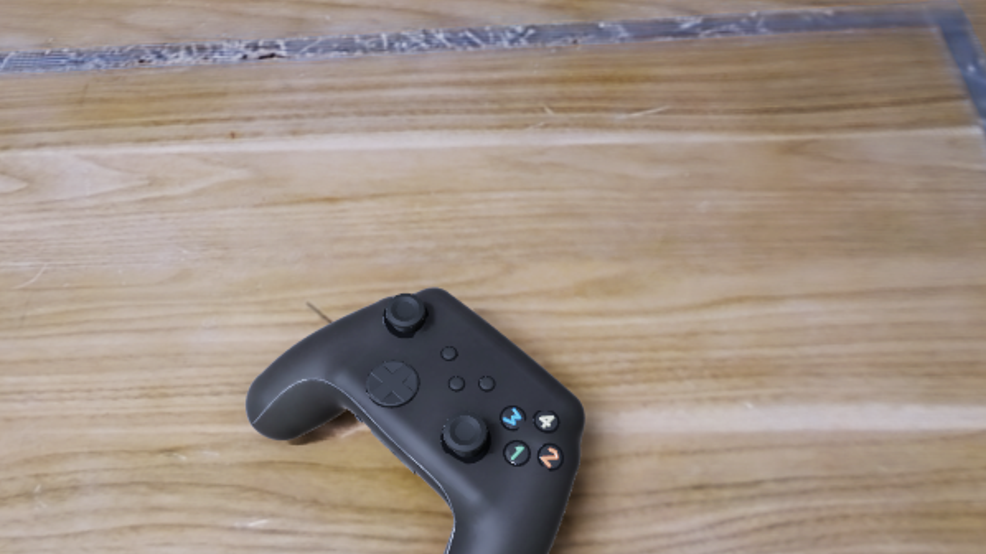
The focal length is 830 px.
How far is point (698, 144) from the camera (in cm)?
47.7
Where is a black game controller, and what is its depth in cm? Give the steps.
Location: (492, 472)
Edges: (330, 323), (548, 553)
Size in pixels = √((548 - 330)² + (553 - 323)²) = 317 px
Physical size ≈ 13.8 cm
Distance = focal length × physical size / size in pixels = 830 × 13.8 / 317 = 36.1 cm
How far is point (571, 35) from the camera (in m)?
0.527
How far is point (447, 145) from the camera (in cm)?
48.6
